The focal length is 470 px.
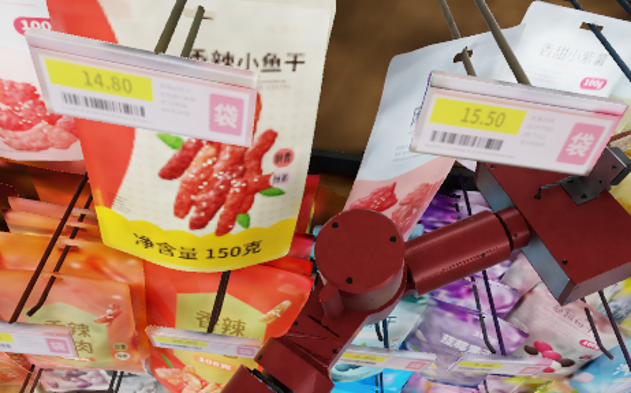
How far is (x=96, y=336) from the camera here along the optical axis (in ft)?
1.842

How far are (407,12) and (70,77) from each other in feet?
1.266

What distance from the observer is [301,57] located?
1.198 feet

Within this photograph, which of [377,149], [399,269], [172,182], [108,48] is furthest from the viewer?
[172,182]

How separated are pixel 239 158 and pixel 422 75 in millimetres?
166

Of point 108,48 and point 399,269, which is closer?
point 108,48

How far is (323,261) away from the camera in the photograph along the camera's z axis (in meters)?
0.302

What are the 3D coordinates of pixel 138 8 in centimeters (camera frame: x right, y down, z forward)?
(-11.5, -12.2, 31.9)

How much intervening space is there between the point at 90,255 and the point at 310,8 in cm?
37.1

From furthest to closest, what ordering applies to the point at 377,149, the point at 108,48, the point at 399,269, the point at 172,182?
the point at 172,182 > the point at 377,149 > the point at 399,269 > the point at 108,48

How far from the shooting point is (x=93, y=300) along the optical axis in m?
0.521

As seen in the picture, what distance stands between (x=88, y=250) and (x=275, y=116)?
0.289 m

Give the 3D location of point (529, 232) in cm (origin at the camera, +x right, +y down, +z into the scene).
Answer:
(17.5, 3.0, 37.2)

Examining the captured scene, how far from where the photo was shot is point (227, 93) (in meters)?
0.236

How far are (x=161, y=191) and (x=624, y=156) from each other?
0.379m

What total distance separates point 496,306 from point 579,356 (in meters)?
0.142

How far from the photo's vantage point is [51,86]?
0.783 feet

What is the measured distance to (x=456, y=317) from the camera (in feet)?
1.845

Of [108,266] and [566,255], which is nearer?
[566,255]

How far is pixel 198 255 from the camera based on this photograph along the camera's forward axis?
459mm

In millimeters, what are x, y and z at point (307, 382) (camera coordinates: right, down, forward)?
(-5, 120, 299)

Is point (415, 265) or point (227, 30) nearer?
point (227, 30)

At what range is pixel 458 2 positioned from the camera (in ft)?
1.659
